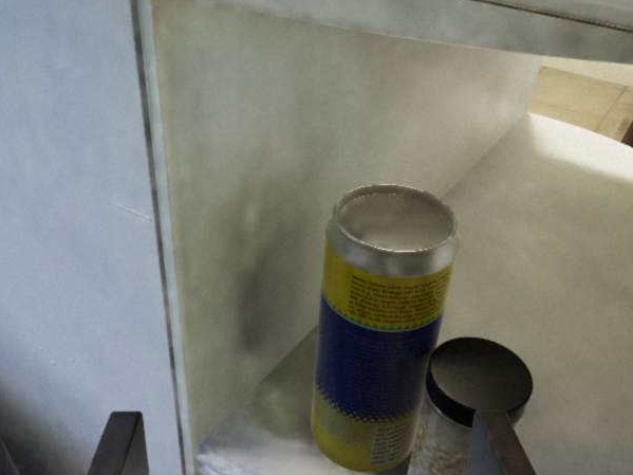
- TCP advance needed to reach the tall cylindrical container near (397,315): 4.0 inches
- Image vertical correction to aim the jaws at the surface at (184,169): up
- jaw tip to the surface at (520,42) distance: 4.4 inches
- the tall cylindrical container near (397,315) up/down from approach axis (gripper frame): 1.1 inches down
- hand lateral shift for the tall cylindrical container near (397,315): 1.6 inches right
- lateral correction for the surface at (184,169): 1.8 inches left
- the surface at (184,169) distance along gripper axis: 4.4 inches
